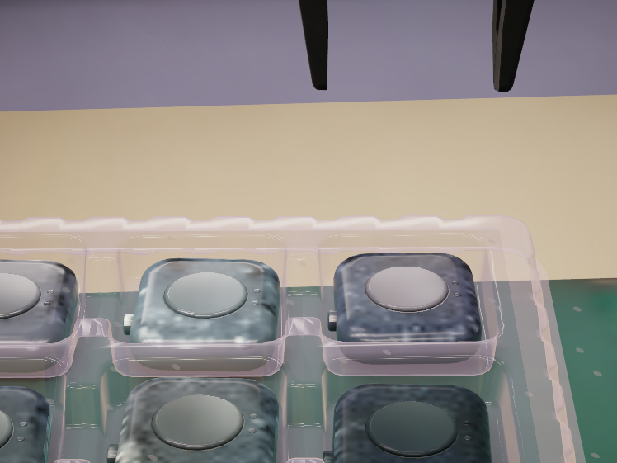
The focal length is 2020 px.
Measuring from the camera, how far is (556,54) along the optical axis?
238.0cm

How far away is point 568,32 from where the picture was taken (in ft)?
7.980

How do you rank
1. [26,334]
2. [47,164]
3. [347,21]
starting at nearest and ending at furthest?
[26,334] < [47,164] < [347,21]

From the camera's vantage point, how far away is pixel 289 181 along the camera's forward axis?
6.962 ft

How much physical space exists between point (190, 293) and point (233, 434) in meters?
0.064

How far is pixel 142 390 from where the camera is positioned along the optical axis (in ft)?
1.674

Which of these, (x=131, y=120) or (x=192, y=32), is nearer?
(x=131, y=120)

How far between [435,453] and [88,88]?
6.073 feet

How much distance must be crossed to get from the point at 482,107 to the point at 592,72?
0.527 ft

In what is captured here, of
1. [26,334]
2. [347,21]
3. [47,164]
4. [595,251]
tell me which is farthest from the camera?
[347,21]

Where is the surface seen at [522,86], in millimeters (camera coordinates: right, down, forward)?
(245, -166, 2310)

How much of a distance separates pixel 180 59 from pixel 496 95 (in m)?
0.375

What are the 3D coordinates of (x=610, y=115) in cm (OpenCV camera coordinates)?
(33.7, -13.0, 225.0)

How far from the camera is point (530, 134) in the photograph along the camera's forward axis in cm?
221.0

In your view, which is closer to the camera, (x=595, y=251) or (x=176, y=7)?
(x=595, y=251)

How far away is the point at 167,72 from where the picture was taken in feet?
7.677

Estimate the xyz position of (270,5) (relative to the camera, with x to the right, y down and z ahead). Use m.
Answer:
(-0.047, -0.280, 2.498)

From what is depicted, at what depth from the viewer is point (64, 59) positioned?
2369 millimetres

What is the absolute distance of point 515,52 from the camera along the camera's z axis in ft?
1.697

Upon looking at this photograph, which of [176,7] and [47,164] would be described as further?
[176,7]

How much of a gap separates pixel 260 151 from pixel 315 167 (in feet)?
0.228

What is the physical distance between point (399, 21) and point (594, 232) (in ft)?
1.725

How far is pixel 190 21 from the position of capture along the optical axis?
8.061 ft
